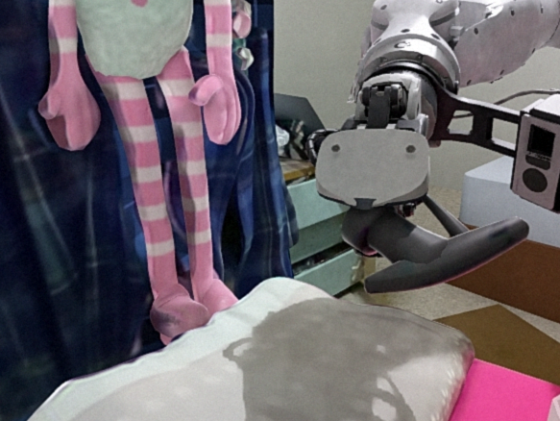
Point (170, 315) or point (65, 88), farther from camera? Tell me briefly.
Probably point (170, 315).
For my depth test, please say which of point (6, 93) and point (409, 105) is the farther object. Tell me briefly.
That's point (6, 93).
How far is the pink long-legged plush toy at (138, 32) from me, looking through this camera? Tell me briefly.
Somewhere near 45.4 centimeters.
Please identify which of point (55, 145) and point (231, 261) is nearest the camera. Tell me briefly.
Closer: point (55, 145)
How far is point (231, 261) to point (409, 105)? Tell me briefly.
Estimated: 51.0 centimeters.
